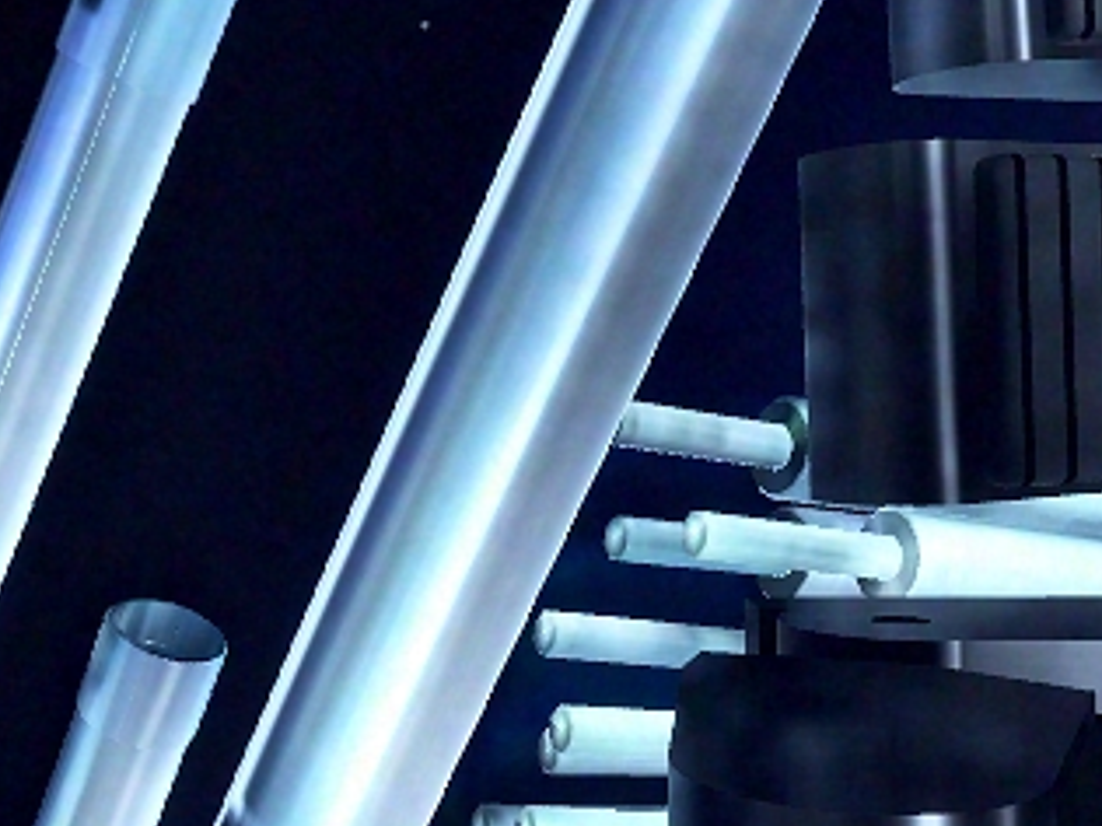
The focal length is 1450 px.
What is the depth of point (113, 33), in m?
0.16
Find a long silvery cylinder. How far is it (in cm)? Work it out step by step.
Pixel: (446, 470)
Opposite edges: (439, 308), (629, 400)
Apparent size = sqrt((629 - 439)^2 + (400 - 308)^2) = 211 px
Real size ≈ 1.5 cm
Depth = focal length * real size / apparent size = 1450 * 1.5 / 211 = 10.3 cm
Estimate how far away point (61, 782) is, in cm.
19.3
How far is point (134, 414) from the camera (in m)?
0.19
